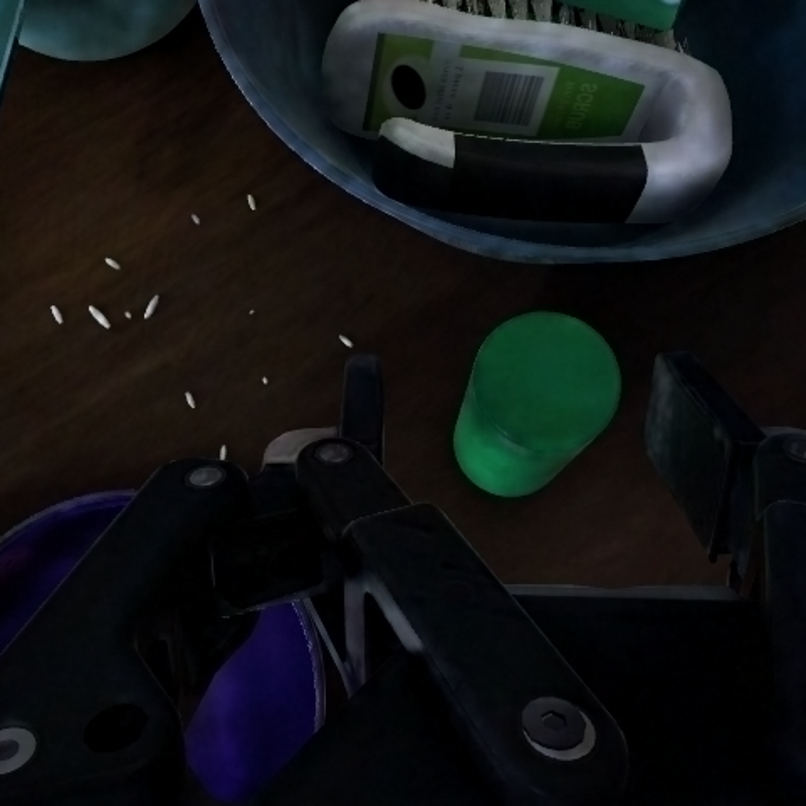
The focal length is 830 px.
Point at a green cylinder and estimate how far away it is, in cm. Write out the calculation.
Position in the image: (526, 412)
Endpoints: (478, 351), (579, 451)
Size in the image = √((579 - 478)² + (451 - 351)²) = 142 px
Physical size ≈ 2.8 cm
Depth = focal length × physical size / size in the image = 830 × 2.8 / 142 = 16.4 cm
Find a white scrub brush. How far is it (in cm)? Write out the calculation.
Position in the image: (642, 111)
Endpoints: (327, 111), (730, 111)
Size in the image = 730 - 327 = 403 px
Physical size ≈ 10.3 cm
Depth = focal length × physical size / size in the image = 830 × 10.3 / 403 = 21.2 cm
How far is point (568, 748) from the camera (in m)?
0.068
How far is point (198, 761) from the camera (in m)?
0.199
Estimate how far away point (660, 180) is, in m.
0.194
